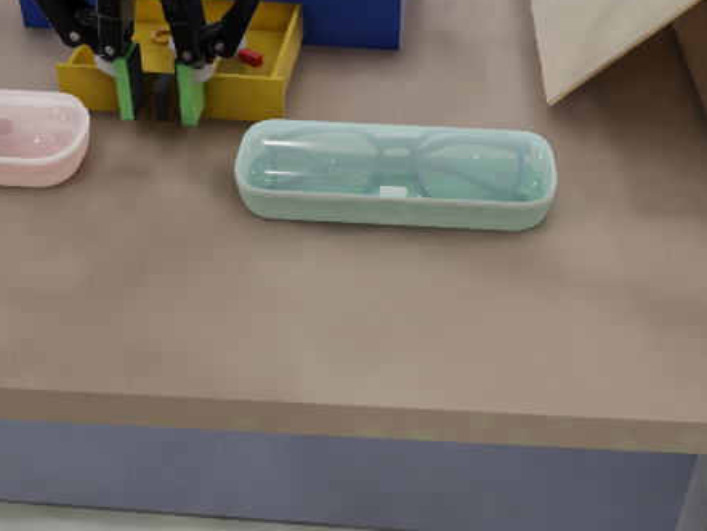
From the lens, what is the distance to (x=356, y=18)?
681mm

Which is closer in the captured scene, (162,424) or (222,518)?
(162,424)

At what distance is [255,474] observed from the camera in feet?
5.170

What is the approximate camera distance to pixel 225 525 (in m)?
0.595

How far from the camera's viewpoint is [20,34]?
2.326 ft

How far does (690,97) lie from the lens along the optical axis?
2.141ft

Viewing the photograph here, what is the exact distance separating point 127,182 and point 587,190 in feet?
0.800

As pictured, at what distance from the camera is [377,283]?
0.516 m

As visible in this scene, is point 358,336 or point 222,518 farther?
point 222,518

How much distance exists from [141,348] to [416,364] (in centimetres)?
12.1

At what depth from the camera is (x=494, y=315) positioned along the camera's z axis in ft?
1.637

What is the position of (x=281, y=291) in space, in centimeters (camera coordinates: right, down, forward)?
(-3.4, 1.2, 51.2)

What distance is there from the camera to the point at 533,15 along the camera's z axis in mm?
704

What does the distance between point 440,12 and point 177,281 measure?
0.318 metres

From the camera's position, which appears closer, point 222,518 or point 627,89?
point 222,518

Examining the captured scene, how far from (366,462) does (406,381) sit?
3.777 feet

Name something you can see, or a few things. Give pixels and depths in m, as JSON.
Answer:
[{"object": "green glasses case", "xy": [359, 172], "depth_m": 0.534}]

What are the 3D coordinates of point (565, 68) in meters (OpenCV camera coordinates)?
(0.123, -0.114, 0.630)
